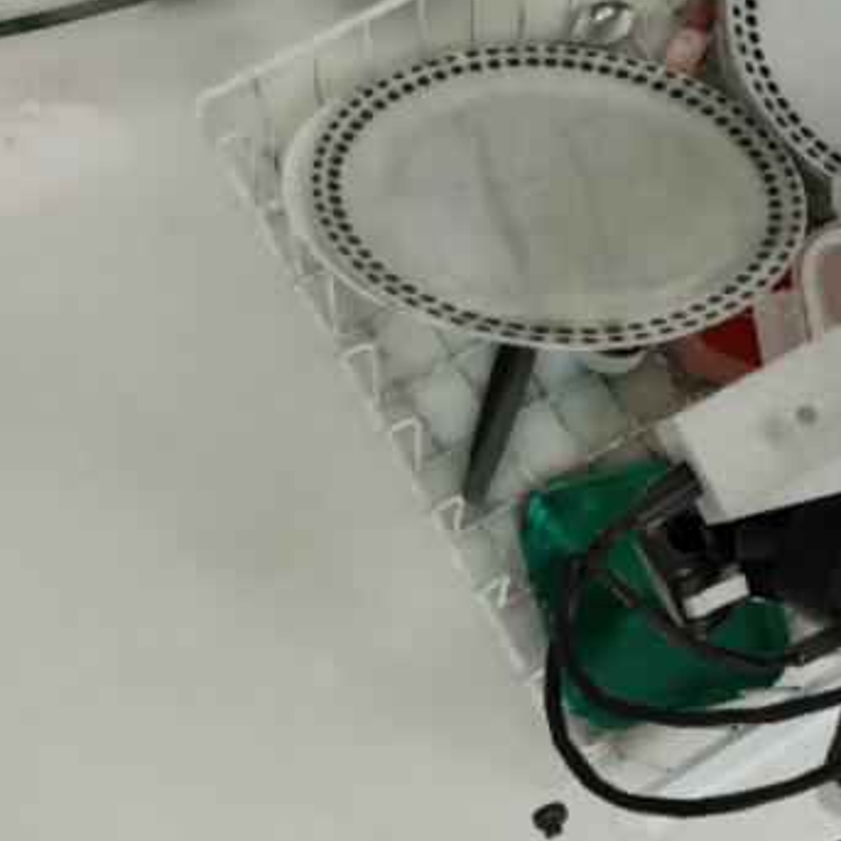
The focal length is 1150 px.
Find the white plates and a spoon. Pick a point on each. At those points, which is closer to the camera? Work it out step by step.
White plates: at (655, 180), depth ≈ 62.8 cm
Spoon: at (609, 28), depth ≈ 71.9 cm
Depths: 62.8 < 71.9
Answer: white plates
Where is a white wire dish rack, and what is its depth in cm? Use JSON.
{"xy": [253, 207], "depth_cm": 57.8}
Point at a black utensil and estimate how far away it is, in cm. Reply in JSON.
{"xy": [501, 400], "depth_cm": 64.5}
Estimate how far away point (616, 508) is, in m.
0.637
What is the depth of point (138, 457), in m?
0.643
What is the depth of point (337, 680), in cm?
61.5
